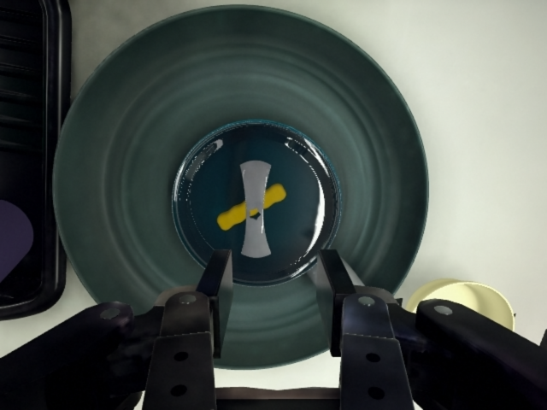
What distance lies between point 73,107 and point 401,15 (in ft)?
0.732

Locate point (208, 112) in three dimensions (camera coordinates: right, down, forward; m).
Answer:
(-0.046, -0.065, 0.248)

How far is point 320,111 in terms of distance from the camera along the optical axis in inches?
9.82

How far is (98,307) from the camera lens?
0.093 metres

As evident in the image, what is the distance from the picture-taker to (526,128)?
0.264m

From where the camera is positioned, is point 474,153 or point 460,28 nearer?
point 460,28

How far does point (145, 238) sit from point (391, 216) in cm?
18.6

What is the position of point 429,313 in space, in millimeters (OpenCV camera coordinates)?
(39, 27, 88)

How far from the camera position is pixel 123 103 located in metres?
0.239

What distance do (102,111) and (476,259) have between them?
0.999ft

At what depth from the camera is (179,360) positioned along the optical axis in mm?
66

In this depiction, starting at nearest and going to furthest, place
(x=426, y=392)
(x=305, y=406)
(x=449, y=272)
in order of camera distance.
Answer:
(x=305, y=406) → (x=426, y=392) → (x=449, y=272)

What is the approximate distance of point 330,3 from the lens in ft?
0.786

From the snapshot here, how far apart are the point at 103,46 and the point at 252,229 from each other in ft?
0.535

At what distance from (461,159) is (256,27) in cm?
17.8

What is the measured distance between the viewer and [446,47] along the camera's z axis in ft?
0.815

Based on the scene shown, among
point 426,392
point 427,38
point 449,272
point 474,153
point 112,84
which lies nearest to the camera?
point 426,392

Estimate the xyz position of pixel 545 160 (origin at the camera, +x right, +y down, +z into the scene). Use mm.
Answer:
(209, -34, 271)

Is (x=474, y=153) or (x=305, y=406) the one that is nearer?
(x=305, y=406)

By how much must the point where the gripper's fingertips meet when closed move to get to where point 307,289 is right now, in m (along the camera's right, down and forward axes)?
(0.026, 0.040, 0.141)

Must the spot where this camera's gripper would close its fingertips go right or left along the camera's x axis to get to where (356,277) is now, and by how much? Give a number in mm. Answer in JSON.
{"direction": "right", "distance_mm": 58}

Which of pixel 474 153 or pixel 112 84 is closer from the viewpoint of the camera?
pixel 112 84

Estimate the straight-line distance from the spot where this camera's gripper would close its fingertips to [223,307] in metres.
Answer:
0.032

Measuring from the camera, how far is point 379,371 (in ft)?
0.207

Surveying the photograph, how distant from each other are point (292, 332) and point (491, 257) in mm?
174

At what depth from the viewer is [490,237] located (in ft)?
0.936

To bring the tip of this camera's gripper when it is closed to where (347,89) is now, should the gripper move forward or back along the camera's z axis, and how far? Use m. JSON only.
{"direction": "forward", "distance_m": 0.098}
